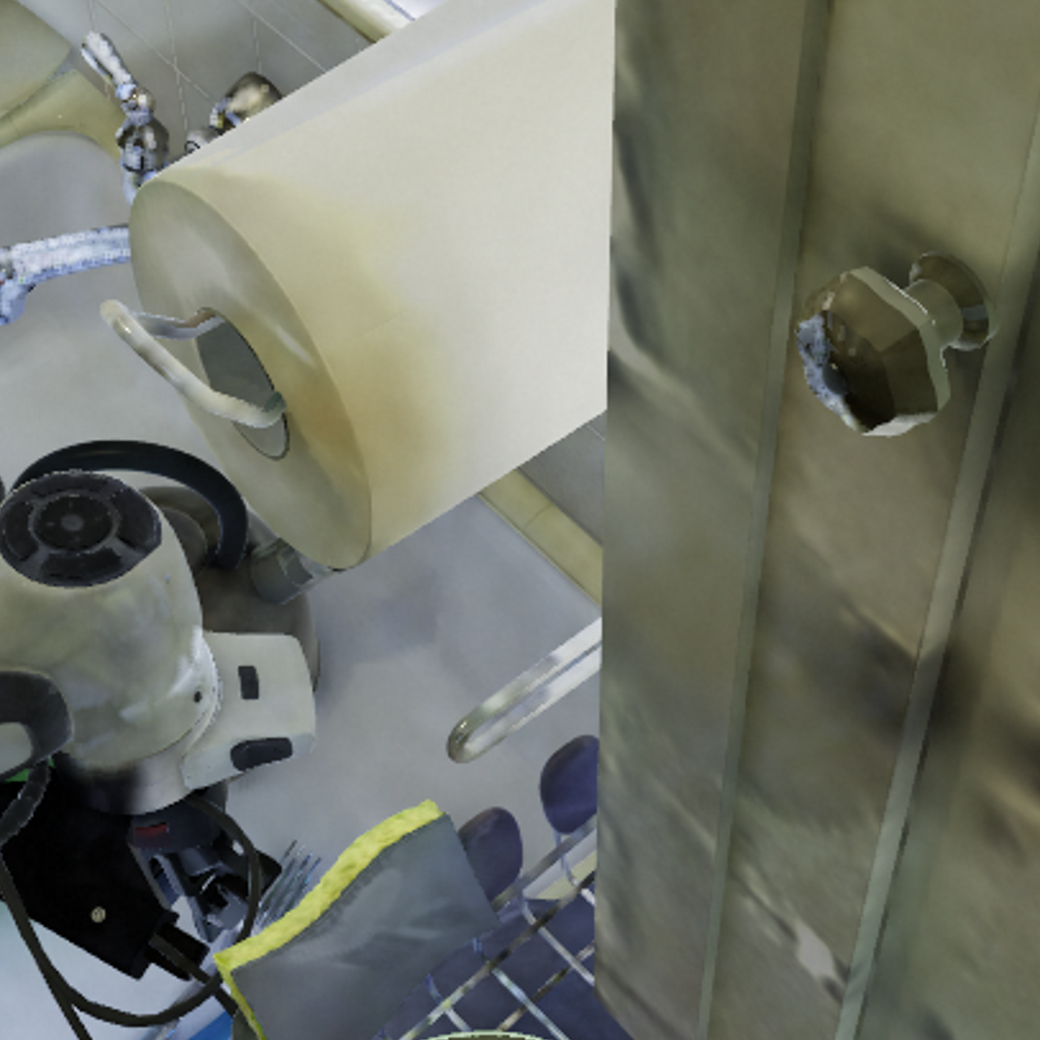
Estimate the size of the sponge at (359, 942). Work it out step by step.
Actual span ≈ 11.3 cm
Edges: (253, 1030), (466, 856)
Span in pixels = √((466 - 253)² + (1030 - 856)²) = 275 px
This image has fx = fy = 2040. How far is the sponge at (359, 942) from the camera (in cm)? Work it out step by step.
Distance = focal length × actual span / span in pixels = 2040 × 11.3 / 275 = 83.8 cm
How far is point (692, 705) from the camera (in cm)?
49.5
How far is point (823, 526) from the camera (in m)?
0.412
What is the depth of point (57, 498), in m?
0.916
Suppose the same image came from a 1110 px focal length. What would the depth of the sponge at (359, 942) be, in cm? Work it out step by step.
Distance = focal length × actual span / span in pixels = 1110 × 11.3 / 275 = 45.6 cm
